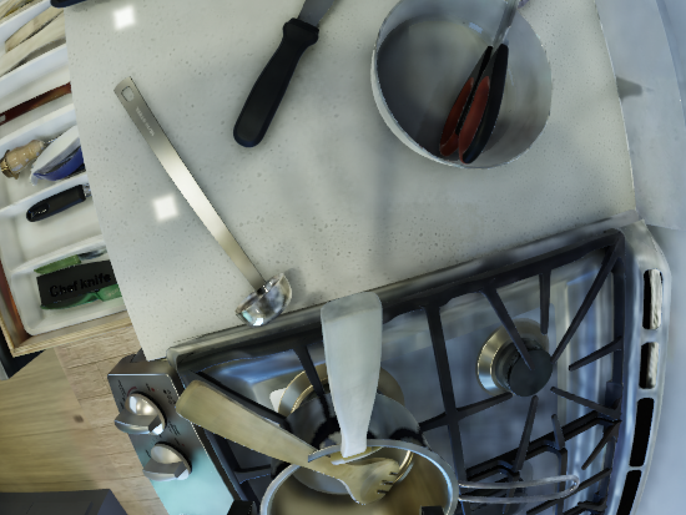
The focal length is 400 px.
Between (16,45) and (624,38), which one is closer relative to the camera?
(624,38)

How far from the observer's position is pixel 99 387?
1.307 metres

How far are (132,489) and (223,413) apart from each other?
1.737m

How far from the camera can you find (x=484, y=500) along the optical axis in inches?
12.23

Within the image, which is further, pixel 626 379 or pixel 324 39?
pixel 626 379

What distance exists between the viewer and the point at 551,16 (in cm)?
37.4

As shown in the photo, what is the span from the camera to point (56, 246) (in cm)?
49.8

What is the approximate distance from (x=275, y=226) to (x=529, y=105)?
0.282 metres

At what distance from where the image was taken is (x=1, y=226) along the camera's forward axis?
1.484 feet

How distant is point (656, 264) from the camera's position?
0.383 m

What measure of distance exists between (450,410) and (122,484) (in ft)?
5.561

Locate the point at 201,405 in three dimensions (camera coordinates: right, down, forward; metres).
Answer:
(-0.079, 0.082, 0.205)

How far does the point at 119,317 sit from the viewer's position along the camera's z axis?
1.519 feet

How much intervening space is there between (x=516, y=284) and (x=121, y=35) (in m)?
0.500

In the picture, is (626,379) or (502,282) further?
(626,379)

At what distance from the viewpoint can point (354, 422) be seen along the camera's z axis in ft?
0.594

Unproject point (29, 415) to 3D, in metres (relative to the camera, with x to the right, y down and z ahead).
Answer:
(-1.373, 0.684, 1.288)
